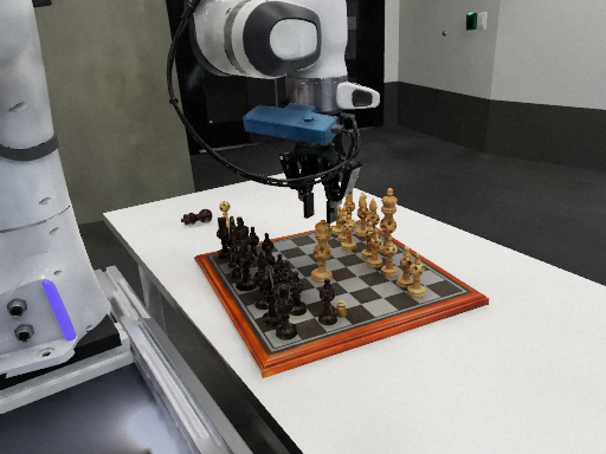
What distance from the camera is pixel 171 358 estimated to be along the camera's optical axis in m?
0.520

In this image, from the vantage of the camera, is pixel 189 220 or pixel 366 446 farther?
pixel 189 220

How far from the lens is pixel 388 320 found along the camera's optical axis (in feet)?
2.316

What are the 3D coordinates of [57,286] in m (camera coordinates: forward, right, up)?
(0.508, -0.251, -0.061)

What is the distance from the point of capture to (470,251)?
3.090 feet

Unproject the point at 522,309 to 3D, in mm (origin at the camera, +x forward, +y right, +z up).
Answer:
(753, 333, -125)

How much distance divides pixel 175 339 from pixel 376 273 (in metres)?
1.347

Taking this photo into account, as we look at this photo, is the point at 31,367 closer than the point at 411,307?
Yes

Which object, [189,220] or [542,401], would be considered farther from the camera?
[189,220]

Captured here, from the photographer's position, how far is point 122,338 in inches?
22.28

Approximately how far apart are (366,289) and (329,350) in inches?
6.29

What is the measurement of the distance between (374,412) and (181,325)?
1612 mm

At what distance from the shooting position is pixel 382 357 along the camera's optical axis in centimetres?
66.1

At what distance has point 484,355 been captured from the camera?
657 mm

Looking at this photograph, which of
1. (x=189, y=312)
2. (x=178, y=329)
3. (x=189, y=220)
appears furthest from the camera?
(x=178, y=329)

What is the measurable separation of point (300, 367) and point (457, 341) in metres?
0.222

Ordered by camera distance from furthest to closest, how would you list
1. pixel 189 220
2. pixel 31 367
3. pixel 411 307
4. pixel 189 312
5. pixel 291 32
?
pixel 189 220, pixel 189 312, pixel 411 307, pixel 291 32, pixel 31 367

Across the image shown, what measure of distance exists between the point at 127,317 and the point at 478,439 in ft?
1.377

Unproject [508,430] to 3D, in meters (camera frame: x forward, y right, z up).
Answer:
(0.537, 0.222, -0.221)

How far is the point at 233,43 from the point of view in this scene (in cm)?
60.5

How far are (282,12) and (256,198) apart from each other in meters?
0.716

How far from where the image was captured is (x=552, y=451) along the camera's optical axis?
51.1 centimetres

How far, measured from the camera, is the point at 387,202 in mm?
863
